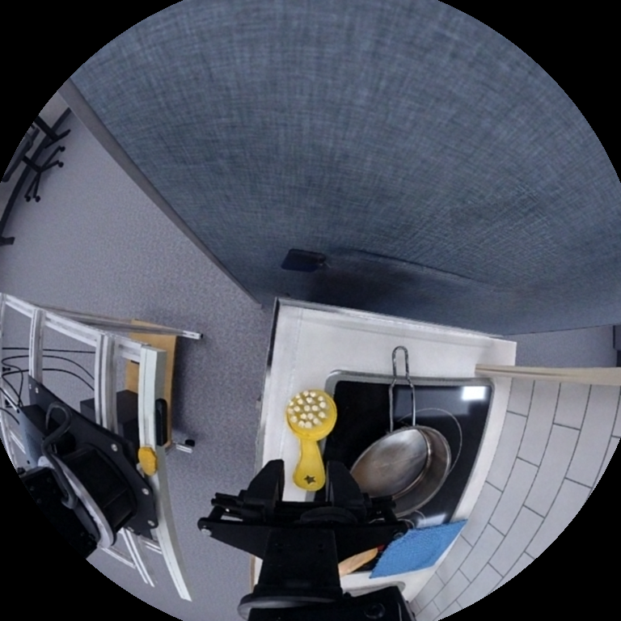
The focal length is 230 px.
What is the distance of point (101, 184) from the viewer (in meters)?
0.856

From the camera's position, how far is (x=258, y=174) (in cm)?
14.1

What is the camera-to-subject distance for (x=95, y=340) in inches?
7.43

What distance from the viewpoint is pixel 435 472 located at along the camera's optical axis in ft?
0.516

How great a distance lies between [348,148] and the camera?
10.8 centimetres

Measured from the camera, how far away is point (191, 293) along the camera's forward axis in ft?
2.681

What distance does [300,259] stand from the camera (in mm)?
286

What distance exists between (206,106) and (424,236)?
200mm

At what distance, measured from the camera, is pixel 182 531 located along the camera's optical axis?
0.654m

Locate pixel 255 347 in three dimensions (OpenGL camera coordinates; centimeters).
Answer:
(-19.6, -13.2, -80.9)

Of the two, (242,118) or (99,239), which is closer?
(242,118)

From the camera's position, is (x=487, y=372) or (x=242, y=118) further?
(x=487, y=372)

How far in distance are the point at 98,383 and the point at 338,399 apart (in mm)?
251

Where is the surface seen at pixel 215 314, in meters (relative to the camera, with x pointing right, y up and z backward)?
(-0.355, -0.014, -0.814)

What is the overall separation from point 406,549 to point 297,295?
0.550m

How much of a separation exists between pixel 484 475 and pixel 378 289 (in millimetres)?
350

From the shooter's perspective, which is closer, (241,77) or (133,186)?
(241,77)
